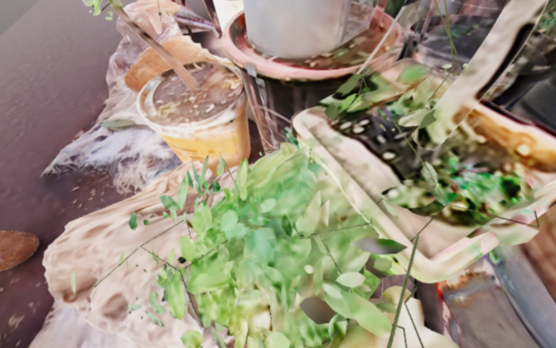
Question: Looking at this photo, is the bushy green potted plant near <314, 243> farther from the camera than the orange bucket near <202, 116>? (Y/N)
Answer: N.

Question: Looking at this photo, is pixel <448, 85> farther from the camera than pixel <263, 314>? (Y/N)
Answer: Y.

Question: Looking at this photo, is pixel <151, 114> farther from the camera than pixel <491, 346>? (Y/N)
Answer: Y.

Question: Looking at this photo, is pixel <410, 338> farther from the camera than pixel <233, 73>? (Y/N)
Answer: N.

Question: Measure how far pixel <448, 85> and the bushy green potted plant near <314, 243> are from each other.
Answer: 252 millimeters.

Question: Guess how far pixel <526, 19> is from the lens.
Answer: 109 millimeters.

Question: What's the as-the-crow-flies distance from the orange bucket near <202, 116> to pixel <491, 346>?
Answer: 474 millimeters.

